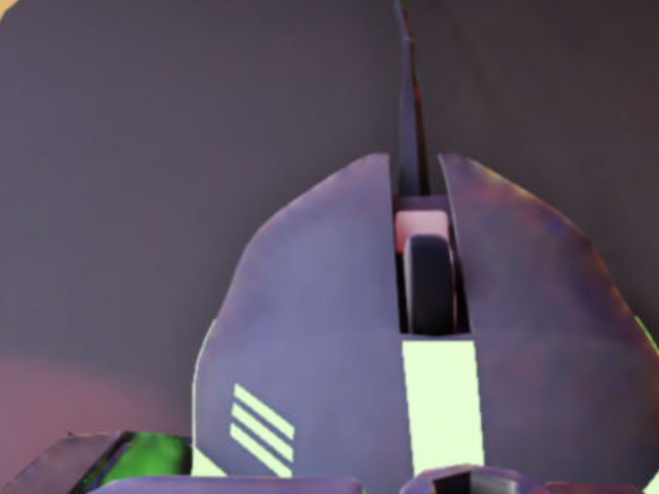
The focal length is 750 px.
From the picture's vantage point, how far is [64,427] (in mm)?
138

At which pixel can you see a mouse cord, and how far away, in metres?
(411, 185), 0.128 metres

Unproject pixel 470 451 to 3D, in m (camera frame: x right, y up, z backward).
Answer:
(0.016, -0.023, -0.082)

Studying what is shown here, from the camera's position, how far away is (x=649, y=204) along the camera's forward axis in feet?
0.501

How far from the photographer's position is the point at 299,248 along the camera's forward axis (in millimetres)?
111

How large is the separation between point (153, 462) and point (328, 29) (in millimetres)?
120

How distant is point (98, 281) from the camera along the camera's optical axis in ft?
0.495

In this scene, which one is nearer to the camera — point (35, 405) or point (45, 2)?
point (35, 405)

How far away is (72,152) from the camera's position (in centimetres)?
16.5

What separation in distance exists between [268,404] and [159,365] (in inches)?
2.26

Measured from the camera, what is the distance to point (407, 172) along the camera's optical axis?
0.425 feet

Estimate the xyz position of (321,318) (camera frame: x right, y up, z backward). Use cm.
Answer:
(-0.1, -0.9, -9.8)

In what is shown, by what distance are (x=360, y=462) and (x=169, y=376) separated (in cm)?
6.7

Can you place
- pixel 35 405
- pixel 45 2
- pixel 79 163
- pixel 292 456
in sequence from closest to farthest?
pixel 292 456
pixel 35 405
pixel 79 163
pixel 45 2

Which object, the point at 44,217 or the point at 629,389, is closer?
the point at 629,389

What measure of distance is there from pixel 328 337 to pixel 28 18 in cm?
13.2

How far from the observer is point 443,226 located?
113 mm

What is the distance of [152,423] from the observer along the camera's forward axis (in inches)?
5.43
